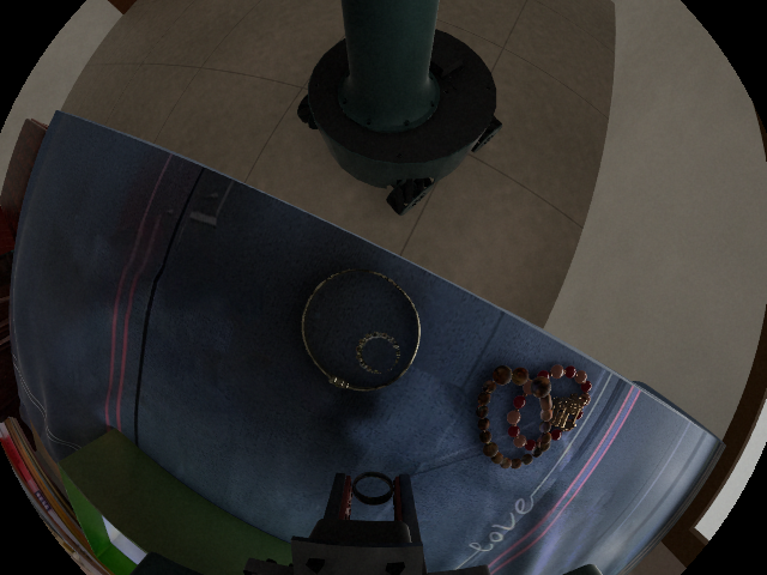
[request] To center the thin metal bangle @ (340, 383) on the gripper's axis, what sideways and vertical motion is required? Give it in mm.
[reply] Left by 16 mm, then up by 55 mm
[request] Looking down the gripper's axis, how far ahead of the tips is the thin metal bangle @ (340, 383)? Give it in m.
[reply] 0.016 m
